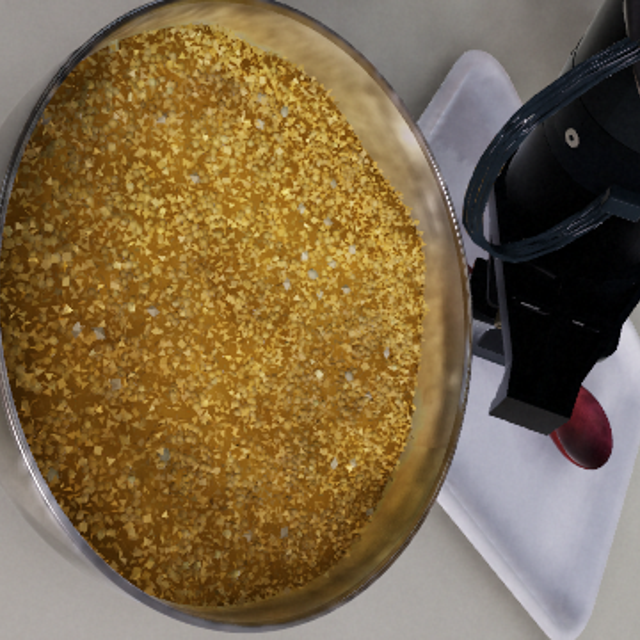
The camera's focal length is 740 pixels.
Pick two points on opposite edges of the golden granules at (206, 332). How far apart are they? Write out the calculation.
Physical size: about 13.9 cm
Edge pixels: (168, 600), (249, 44)
Size in pixels = sqrt((249 - 168)^2 + (600 - 44)^2) = 562 px
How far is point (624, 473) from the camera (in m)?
0.431
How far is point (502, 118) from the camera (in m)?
0.375
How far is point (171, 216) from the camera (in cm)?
17.3
